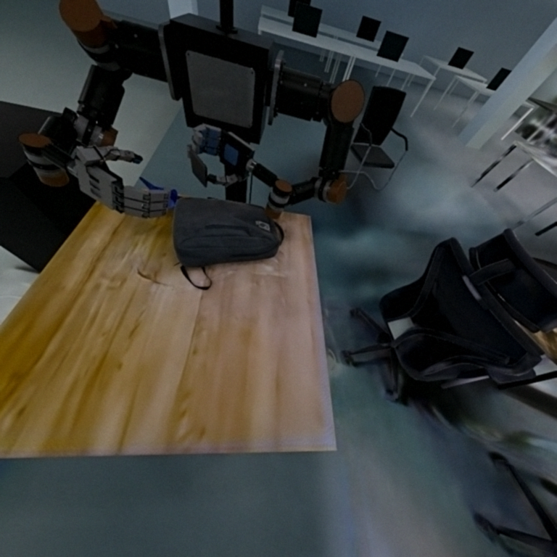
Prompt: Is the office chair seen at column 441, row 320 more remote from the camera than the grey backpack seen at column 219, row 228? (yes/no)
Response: Yes

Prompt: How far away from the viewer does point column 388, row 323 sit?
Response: 116.4 centimetres

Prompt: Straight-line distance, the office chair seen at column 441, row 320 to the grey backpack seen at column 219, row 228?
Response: 106.3 centimetres

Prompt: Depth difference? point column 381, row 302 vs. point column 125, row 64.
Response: 56.4 centimetres

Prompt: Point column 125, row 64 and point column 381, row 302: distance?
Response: 161.6 centimetres

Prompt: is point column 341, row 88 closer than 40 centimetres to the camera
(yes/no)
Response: No

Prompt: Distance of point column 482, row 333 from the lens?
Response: 74.0 centimetres

